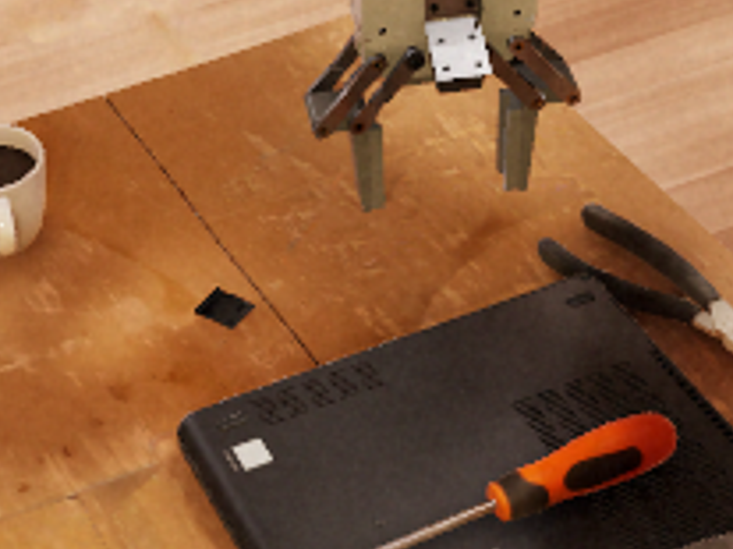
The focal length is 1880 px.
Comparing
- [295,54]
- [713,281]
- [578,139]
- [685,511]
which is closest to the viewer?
[685,511]

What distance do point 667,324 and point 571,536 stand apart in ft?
0.628

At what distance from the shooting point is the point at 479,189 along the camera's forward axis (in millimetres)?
1157

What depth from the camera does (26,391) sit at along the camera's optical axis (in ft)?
3.386

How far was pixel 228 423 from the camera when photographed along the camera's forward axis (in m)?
0.971

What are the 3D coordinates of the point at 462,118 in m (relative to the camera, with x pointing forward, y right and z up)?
(1.211, 0.061, 0.100)

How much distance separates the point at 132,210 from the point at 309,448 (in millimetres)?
254

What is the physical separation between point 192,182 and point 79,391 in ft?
0.623

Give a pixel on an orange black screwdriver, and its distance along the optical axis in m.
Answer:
(522, 494), 0.911 m

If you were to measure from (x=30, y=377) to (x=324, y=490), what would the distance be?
20.1 centimetres

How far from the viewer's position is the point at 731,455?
95.4 cm

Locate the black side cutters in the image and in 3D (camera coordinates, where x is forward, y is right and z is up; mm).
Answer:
(656, 302), at (1059, 159, -15)

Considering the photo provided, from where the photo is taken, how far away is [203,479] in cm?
96.0

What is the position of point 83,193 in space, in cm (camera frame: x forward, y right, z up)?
(116.2, -17.6, 5.1)

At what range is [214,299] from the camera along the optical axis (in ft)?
3.553

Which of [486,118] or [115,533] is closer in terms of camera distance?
[115,533]

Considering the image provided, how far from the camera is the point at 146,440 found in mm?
1003

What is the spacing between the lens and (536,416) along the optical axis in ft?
3.199

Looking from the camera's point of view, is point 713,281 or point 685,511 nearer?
point 685,511
